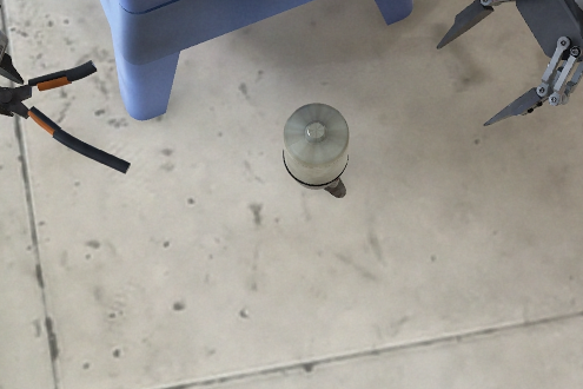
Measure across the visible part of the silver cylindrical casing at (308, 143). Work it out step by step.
True size ≈ 5.6 cm
Edges: (284, 143), (348, 143)
Size in pixels = 348 - 284 = 64 px
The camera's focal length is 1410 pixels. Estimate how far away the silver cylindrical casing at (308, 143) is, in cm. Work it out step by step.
Distance from the camera = focal length · true size / size in pixels = 1410 · 5.6 / 64 = 123.4 cm
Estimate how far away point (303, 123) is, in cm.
124.2
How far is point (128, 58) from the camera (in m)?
1.254
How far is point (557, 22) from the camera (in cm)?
118.3
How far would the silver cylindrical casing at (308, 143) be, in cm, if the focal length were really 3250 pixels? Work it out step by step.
Distance from the camera = focal length · true size / size in pixels = 3250 · 5.6 / 64 = 284.4 cm
